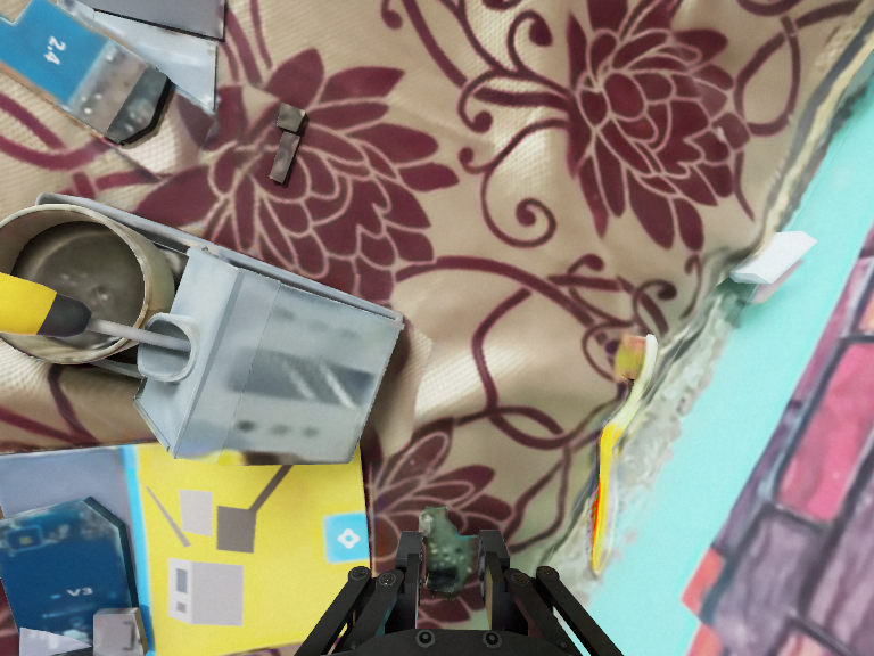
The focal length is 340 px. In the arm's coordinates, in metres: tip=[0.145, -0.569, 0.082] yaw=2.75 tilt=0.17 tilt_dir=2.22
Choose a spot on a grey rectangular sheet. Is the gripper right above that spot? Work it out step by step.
Grey rectangular sheet: pixel (192, 16)
Spot straight below the gripper: (428, 463)
Gap right in the image ≈ -0.115 m
Gap up in the image ≈ 0.240 m
Image right, in the arm's axes = (cos(yaw), sin(yaw)) = (cos(2.75), sin(2.75)) = (-0.924, 0.382)
Image up, in the arm's axes = (-sin(yaw), cos(yaw)) = (-0.382, -0.924)
Move = gap right · image right + gap up · image up = -0.115 · (-0.924, 0.382) + 0.240 · (-0.382, -0.924) = (0.015, -0.266) m
Goal = tip + move = (0.145, -0.569) + (0.015, -0.266) = (0.160, -0.835) m
Length of the move = √(0.015² + (-0.266)²) = 0.266 m
Lined up (within 0.02 m)? 0.266 ≥ 0.02, so no
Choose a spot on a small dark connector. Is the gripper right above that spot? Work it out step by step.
Small dark connector: pixel (289, 138)
Spot straight below the gripper: (428, 463)
Gap right in the image ≈ -0.072 m
Gap up in the image ≈ 0.185 m
Image right, in the arm's axes = (cos(yaw), sin(yaw)) = (cos(2.75), sin(2.75)) = (-0.924, 0.382)
Image up, in the arm's axes = (-sin(yaw), cos(yaw)) = (-0.382, -0.924)
Move = gap right · image right + gap up · image up = -0.072 · (-0.924, 0.382) + 0.185 · (-0.382, -0.924) = (-0.004, -0.198) m
Goal = tip + move = (0.145, -0.569) + (-0.004, -0.198) = (0.141, -0.767) m
Length of the move = √((-0.004)² + (-0.198)²) = 0.198 m
Lined up (within 0.02 m)? 0.198 ≥ 0.02, so no
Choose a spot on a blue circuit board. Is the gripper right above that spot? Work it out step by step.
Blue circuit board: pixel (38, 62)
Spot straight below the gripper: (428, 463)
Gap right in the image ≈ -0.183 m
Gap up in the image ≈ 0.212 m
Image right, in the arm's axes = (cos(yaw), sin(yaw)) = (cos(2.75), sin(2.75)) = (-0.924, 0.382)
Image up, in the arm's axes = (-sin(yaw), cos(yaw)) = (-0.382, -0.924)
Move = gap right · image right + gap up · image up = -0.183 · (-0.924, 0.382) + 0.212 · (-0.382, -0.924) = (0.088, -0.266) m
Goal = tip + move = (0.145, -0.569) + (0.088, -0.266) = (0.233, -0.835) m
Length of the move = √(0.088² + (-0.266)²) = 0.280 m
Lined up (within 0.02 m)? 0.280 ≥ 0.02, so no
